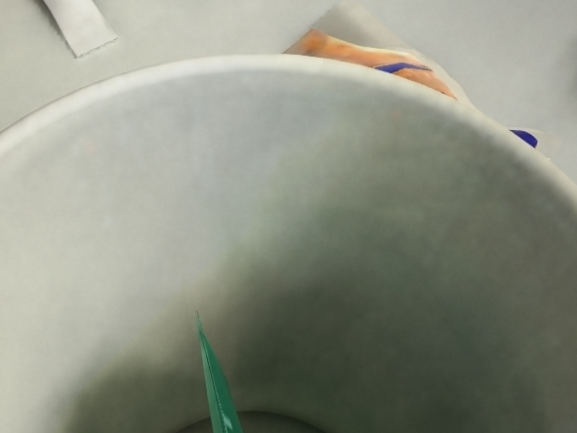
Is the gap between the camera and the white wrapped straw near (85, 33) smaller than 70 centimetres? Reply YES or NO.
YES
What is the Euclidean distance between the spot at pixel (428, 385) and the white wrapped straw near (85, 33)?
20.6 centimetres
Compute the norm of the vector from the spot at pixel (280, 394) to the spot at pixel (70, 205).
8.3 centimetres
